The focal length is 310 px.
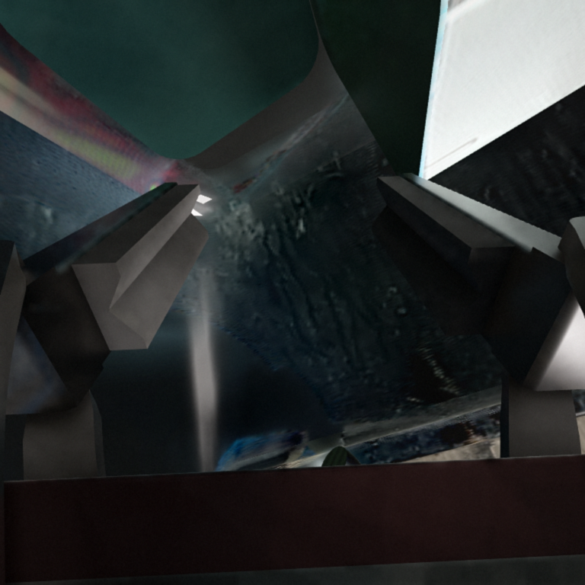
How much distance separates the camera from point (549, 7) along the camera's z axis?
0.084 metres

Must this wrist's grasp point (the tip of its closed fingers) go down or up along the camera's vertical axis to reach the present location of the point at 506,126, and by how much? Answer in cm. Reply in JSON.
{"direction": "up", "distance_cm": 3.9}

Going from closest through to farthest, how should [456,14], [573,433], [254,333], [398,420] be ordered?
[573,433], [456,14], [398,420], [254,333]

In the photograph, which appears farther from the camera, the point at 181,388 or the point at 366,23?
the point at 181,388

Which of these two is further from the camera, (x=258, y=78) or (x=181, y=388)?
(x=181, y=388)

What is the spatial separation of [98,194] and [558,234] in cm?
30.7

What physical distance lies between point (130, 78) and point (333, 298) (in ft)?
0.629

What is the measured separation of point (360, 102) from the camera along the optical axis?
173 millimetres

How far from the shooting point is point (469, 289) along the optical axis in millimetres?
60

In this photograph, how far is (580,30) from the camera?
0.324 ft

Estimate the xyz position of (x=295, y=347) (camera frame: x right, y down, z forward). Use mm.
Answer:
(3, 46, 258)

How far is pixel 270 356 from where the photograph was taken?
0.264m

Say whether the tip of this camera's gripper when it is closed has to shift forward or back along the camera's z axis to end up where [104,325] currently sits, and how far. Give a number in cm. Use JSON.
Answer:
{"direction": "back", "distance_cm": 5.6}

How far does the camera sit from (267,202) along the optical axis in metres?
0.277

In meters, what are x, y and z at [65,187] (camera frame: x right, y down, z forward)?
(-0.128, -0.059, 0.173)

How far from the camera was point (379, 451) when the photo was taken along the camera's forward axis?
24.8 cm

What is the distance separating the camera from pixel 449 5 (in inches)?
2.79

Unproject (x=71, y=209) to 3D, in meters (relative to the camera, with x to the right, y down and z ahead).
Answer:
(-0.126, -0.047, 0.175)

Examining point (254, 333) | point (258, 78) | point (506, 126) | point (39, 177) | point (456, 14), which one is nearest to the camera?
point (456, 14)

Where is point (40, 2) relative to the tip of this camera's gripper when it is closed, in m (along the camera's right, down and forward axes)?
(-0.103, -0.087, 0.012)

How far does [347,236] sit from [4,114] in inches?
8.54

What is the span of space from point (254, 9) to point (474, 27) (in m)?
0.131

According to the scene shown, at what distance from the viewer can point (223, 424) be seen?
0.870ft

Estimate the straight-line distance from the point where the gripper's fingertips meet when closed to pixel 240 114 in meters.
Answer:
0.135

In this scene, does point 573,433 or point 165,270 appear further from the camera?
point 165,270

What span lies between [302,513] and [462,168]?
273mm

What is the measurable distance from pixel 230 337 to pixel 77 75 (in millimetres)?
197
